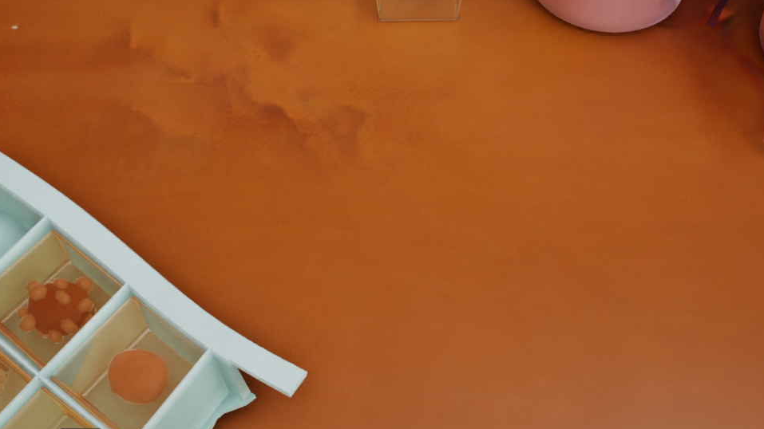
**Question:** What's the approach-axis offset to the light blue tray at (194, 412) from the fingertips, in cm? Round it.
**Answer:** Estimated 5 centimeters.

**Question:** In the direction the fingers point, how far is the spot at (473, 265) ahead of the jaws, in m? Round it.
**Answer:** Close to 0.11 meters.

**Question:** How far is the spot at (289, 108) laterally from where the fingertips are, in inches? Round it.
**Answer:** 2 inches left, approximately.

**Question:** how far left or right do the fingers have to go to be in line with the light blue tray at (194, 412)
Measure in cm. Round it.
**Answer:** 6 centimeters left to line up with the light blue tray at (194, 412).

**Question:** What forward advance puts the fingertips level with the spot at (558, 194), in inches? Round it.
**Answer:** Looks like 5 inches.

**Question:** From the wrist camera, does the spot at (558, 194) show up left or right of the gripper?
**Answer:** The spot at (558, 194)? right.

